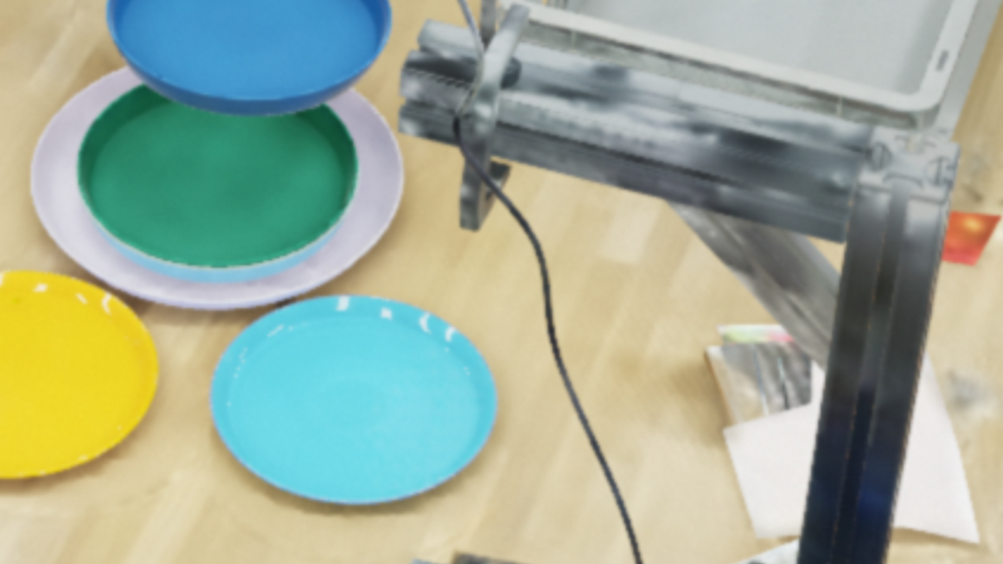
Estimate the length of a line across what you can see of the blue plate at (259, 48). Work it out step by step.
Actual span ≈ 18.3 cm
Edge pixels: (106, 22), (390, 22)
Apparent span = 390 − 106 = 284 px
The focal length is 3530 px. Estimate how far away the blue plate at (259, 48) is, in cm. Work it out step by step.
Depth = focal length × actual span ÷ apparent span = 3530 × 18.3 ÷ 284 = 227.5 cm
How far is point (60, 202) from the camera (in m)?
2.33
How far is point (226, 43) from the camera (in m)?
2.27
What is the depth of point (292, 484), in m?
2.13
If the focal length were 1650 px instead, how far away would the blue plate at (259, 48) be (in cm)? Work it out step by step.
Depth = focal length × actual span ÷ apparent span = 1650 × 18.3 ÷ 284 = 106.3 cm
